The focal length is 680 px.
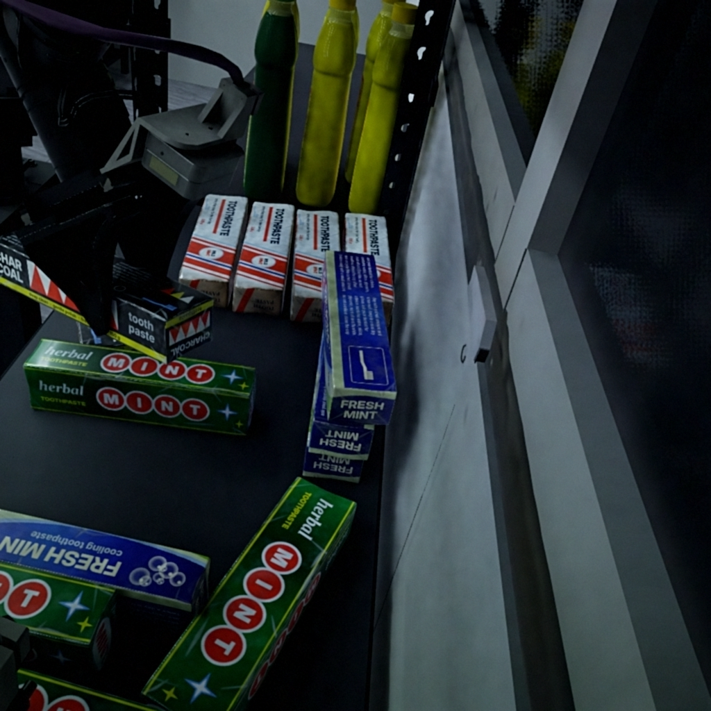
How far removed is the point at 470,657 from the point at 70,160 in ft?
1.189

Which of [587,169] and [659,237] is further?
[587,169]

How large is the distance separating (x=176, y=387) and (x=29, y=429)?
12.7cm

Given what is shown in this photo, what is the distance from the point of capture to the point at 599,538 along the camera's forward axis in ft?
0.631

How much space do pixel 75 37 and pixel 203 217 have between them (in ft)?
1.531

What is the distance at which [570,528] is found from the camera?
21.3 cm

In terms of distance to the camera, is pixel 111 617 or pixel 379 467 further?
pixel 379 467

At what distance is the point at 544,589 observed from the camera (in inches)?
9.16

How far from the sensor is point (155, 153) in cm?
38.3

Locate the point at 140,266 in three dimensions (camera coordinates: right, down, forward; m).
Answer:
(-0.161, -0.066, 0.510)

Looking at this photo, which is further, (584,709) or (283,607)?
(283,607)

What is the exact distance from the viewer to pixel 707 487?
0.171 m

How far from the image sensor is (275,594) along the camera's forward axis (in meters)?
0.437

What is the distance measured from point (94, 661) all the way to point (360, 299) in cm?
33.7

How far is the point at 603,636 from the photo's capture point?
17.9 cm

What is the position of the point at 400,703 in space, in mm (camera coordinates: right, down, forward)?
(27, 209, 409)

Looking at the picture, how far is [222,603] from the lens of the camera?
0.426m
